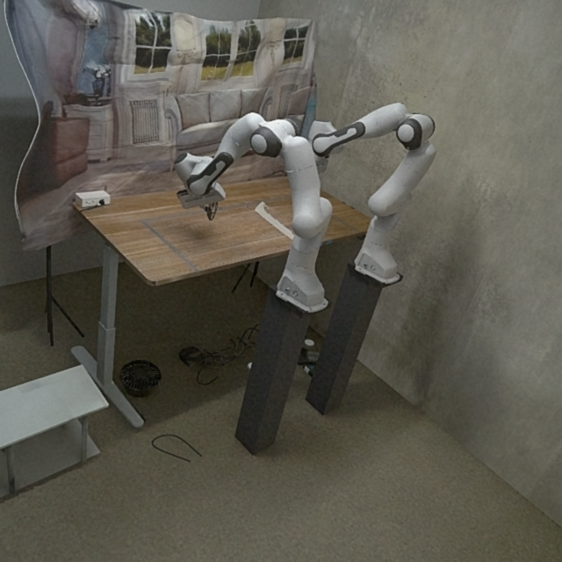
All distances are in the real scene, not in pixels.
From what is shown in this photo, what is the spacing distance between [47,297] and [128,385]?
0.610 meters

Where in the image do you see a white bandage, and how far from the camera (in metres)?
(284, 229), 2.717 metres

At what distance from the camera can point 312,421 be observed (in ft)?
9.334

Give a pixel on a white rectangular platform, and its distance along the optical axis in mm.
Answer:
(73, 403), 2198 mm

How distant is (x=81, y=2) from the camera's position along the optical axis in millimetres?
2038

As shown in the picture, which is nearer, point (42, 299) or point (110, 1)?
point (110, 1)

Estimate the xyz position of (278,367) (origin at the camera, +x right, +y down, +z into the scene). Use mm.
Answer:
(-9, 370, 2301)

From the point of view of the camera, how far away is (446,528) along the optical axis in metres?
2.447

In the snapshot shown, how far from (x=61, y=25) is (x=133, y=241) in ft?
2.848

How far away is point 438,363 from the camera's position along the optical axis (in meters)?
2.928

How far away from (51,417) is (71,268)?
1611 millimetres

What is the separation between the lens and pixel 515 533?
8.208 feet

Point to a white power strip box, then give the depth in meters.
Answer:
(99, 198), 2.497 meters

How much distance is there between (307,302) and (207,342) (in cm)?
128.4

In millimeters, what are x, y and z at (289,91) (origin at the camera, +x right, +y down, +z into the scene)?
(48, -1081, 3070)

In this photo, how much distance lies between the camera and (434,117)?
8.773 ft

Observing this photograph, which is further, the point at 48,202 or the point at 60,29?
the point at 48,202

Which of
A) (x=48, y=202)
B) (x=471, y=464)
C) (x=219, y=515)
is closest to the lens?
(x=219, y=515)

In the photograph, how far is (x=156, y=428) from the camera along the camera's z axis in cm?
258.3

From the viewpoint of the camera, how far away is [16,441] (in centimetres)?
199.5

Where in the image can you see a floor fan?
[135, 377]
